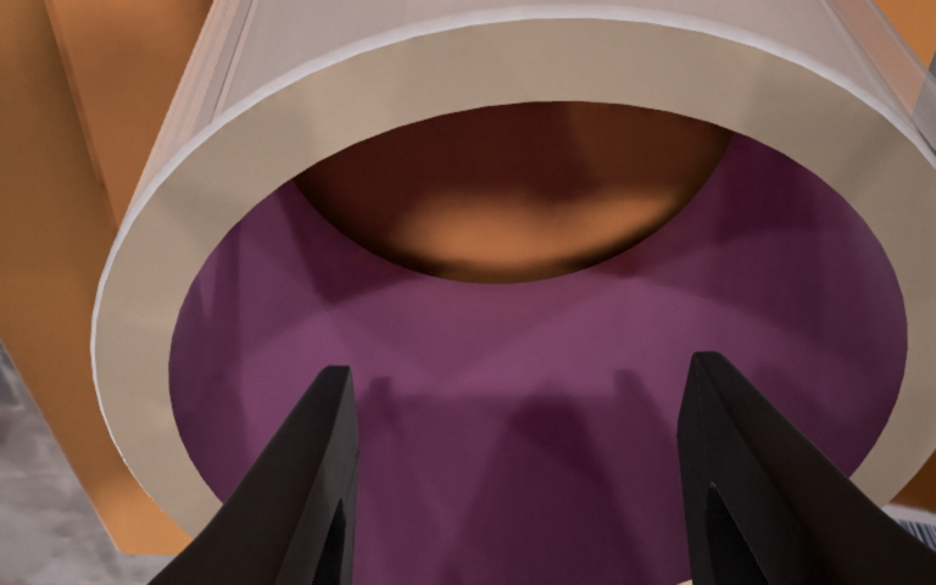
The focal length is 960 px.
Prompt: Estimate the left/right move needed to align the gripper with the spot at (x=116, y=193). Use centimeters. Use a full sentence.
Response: Lining my fingers up with the spot at (x=116, y=193) takes a sideways move of 7.3cm left.

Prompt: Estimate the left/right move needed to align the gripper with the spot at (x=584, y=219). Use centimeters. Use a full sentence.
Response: Lining my fingers up with the spot at (x=584, y=219) takes a sideways move of 1.7cm right.

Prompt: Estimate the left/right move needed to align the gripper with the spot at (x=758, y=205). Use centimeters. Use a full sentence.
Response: Lining my fingers up with the spot at (x=758, y=205) takes a sideways move of 4.3cm right.

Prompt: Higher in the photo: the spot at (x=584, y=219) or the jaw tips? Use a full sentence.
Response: The spot at (x=584, y=219) is higher in the photo.

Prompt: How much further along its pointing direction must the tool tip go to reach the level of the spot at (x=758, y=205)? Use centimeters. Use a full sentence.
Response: Looking down the gripper's axis, the fingertips are behind the spot at (x=758, y=205) by 5.3cm.

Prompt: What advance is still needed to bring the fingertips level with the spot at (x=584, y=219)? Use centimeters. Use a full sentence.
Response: The approach-axis offset between the TCP and the spot at (x=584, y=219) is 7.6cm.

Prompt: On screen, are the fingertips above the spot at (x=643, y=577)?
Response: Yes.

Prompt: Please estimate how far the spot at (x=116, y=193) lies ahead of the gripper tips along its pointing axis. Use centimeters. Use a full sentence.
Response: The along-axis distance from the fingertips to the spot at (x=116, y=193) works out to 7.4cm.

